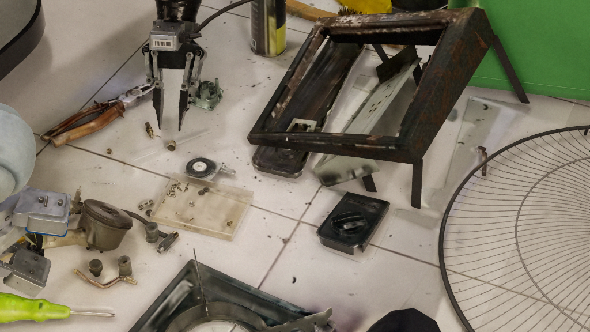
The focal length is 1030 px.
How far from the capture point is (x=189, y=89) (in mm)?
1509

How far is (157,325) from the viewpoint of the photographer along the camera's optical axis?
4.224ft

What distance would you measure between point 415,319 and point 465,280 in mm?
106

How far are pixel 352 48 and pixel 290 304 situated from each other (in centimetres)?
56.0

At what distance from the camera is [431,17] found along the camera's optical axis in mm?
1505

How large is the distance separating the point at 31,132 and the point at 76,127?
0.511 m

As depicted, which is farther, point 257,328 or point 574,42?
point 574,42

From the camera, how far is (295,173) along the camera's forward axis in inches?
57.94

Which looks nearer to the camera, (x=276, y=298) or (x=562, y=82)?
(x=276, y=298)

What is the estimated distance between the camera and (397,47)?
1708mm

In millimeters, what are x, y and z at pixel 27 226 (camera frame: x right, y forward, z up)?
(-283, 1088, -64)

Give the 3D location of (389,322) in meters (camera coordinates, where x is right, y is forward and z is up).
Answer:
(0.115, 1.254, -0.191)

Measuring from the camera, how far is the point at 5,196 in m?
1.014

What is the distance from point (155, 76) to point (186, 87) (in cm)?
4.8

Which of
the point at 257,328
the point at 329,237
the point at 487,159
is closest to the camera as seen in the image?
the point at 257,328

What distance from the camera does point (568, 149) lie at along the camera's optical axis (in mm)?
1482

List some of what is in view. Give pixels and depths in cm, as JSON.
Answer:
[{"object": "black knob panel", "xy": [349, 222], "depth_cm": 138.9}, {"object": "pliers", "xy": [132, 95], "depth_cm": 160.8}, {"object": "translucent plastic tray", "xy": [216, 202], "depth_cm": 144.9}, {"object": "wire fan guard", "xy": [456, 308], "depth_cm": 128.7}, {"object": "spray can", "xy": [268, 40], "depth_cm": 167.4}]

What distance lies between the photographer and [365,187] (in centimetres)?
146.0
